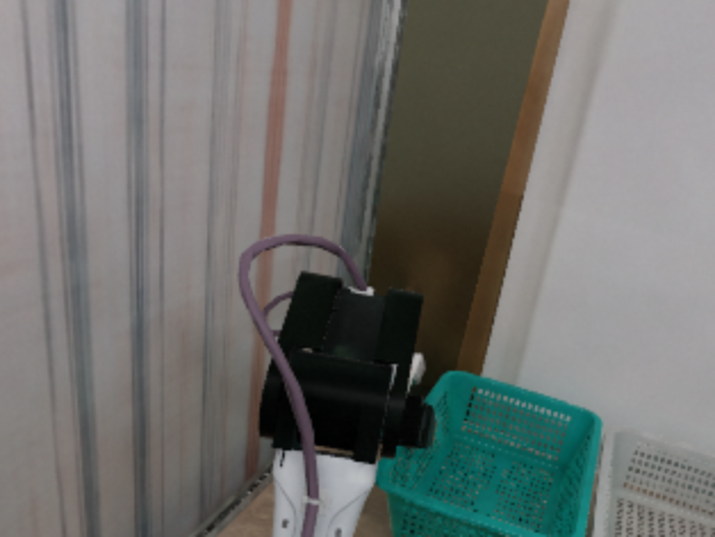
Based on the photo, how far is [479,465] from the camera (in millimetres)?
982

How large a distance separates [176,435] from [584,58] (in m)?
0.76

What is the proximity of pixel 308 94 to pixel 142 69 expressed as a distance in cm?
29.1

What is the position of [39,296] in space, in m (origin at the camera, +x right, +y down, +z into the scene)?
(-0.248, 0.028, 0.584)

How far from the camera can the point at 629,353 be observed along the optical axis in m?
1.04

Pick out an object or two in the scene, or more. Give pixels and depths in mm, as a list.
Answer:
- teal plastic basket (581, 424): 975 mm

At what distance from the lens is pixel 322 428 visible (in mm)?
422

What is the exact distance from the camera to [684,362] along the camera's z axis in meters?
1.00

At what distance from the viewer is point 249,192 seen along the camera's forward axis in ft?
2.70

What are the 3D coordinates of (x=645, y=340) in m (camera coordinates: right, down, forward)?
(0.477, 0.118, 1.019)

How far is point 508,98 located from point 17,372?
201.8 centimetres

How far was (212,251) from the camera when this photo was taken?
784mm

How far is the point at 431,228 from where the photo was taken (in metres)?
2.56

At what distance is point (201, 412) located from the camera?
84.1cm

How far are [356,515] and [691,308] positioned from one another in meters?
0.78
